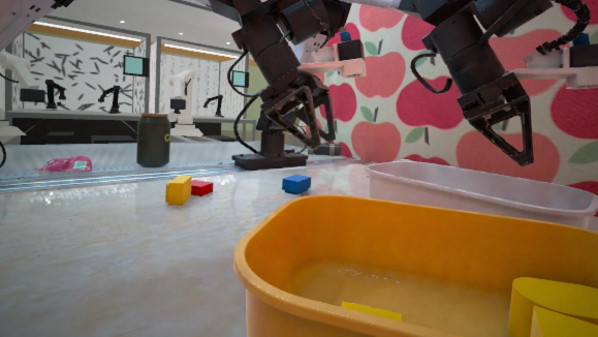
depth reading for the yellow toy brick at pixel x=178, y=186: 0.41 meters
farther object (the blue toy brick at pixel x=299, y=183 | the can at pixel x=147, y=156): the can
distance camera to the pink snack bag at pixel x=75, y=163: 0.55 meters
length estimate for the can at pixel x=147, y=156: 0.12 meters
